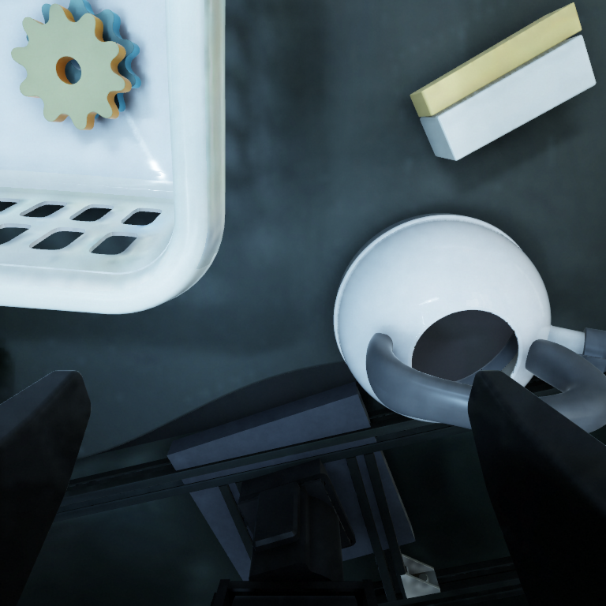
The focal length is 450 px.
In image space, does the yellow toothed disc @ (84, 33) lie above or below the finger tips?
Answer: Above
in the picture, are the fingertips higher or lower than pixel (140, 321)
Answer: Lower
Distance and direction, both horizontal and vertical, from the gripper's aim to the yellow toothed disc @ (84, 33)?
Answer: 9.8cm left, then 5.6cm up
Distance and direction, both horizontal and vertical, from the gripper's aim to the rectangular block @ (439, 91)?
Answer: 6.9cm right, then 3.2cm up
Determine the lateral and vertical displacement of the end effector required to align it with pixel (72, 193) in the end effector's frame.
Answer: 12.6cm left, then 2.2cm down
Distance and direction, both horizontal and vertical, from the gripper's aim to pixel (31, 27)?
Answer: 12.2cm left, then 5.8cm up
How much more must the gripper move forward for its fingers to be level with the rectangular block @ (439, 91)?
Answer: ~17.2cm
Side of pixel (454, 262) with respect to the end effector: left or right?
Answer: Right
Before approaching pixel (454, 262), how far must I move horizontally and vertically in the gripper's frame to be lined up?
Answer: 7.9cm right, then 4.0cm down
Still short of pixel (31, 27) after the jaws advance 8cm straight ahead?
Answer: Yes
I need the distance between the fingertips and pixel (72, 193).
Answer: ~22.5cm
